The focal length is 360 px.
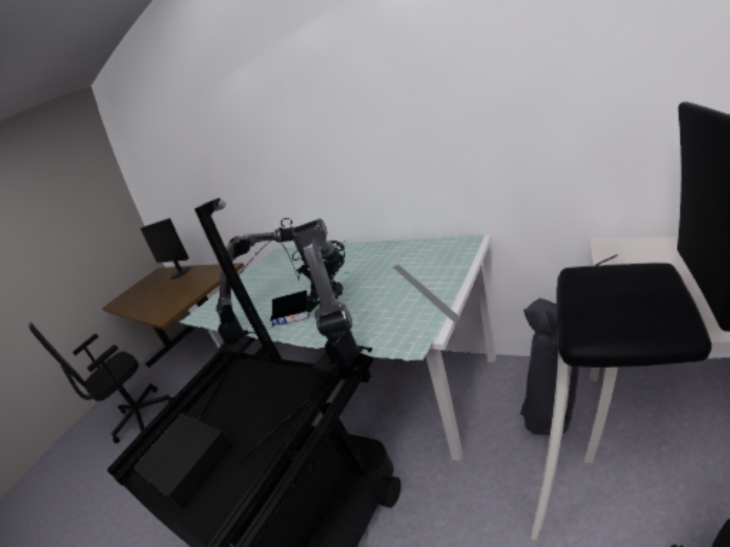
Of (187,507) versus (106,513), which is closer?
(187,507)

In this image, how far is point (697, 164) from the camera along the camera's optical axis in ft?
2.018

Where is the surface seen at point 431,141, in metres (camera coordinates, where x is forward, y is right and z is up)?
(1.468, 0.290, 0.577)

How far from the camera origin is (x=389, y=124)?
4.962 feet

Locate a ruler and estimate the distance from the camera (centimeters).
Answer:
(408, 278), 143.9 centimeters

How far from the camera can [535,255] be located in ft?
4.945

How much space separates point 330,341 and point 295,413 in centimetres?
24.7

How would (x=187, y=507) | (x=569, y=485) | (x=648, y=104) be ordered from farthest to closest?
1. (x=569, y=485)
2. (x=648, y=104)
3. (x=187, y=507)

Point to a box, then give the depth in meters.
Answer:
(181, 469), 0.791 meters

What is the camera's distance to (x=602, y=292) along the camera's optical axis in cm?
89.6

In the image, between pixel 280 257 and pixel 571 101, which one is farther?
pixel 280 257

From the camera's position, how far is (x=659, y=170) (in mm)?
1027

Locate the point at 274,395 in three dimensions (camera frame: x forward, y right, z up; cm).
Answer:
(109.7, -29.7, -40.0)

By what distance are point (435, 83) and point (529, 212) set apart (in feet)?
2.243

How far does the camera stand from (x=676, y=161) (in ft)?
3.175

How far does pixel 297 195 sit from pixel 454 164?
37.05 inches

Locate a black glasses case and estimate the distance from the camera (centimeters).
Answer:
(283, 308), 146.0 centimeters

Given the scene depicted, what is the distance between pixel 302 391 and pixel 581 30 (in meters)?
1.614

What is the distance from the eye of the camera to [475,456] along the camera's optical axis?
1391 mm

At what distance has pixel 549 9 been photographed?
93.1cm
